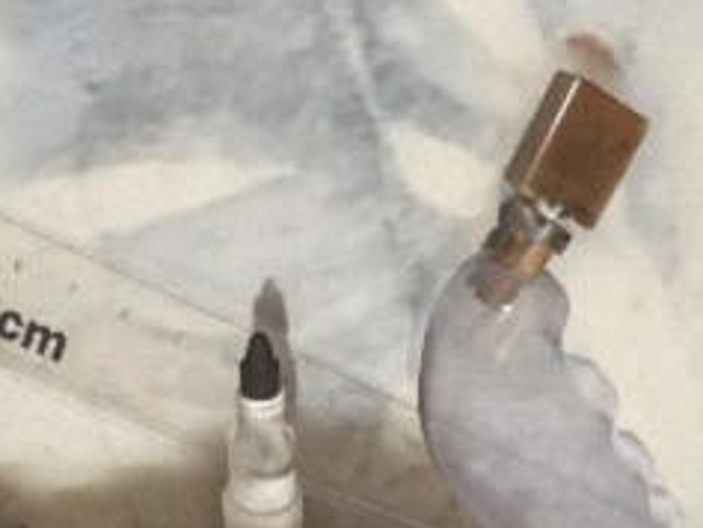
straight-line distance the translucent glass cutter near (547, 499) to the point at (295, 499) - 50 mm
the translucent glass cutter near (547, 499) depth value - 114 mm
the point at (286, 461) depth (from camera) - 87 mm
distance from camera to the point at (259, 520) - 88 mm
the point at (544, 111) depth value - 100 mm
Euclidean the point at (259, 520)–the point at (544, 111) - 74 mm
the point at (286, 526) → the point at (286, 461) length - 11 mm
